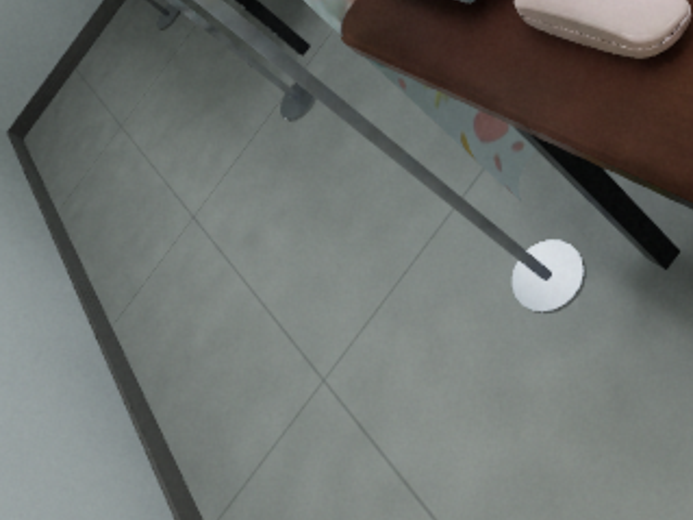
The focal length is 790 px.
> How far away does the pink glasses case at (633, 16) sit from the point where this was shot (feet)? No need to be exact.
2ft
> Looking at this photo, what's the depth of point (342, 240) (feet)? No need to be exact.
6ft
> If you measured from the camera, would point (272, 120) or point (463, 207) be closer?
Point (463, 207)
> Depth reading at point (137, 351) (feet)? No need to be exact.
7ft
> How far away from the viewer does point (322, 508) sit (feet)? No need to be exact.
5ft
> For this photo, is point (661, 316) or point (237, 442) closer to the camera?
Point (661, 316)
